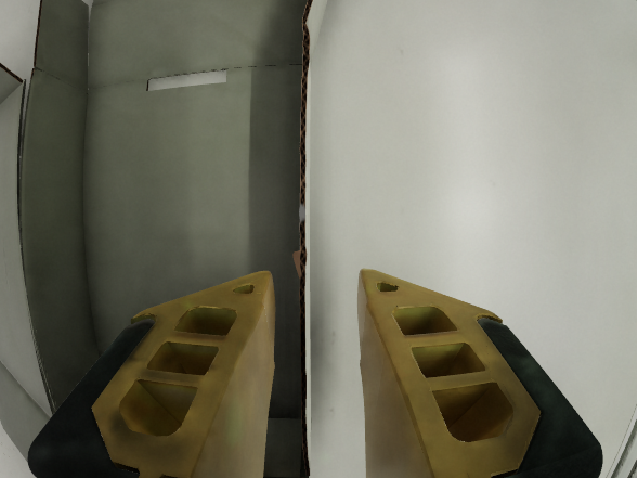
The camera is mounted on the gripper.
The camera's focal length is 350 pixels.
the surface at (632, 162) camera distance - 127 millimetres
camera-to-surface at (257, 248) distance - 127 millimetres
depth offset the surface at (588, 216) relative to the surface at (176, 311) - 65 millimetres
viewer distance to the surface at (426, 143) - 126 millimetres
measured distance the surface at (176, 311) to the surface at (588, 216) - 172 millimetres
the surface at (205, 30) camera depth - 115 millimetres
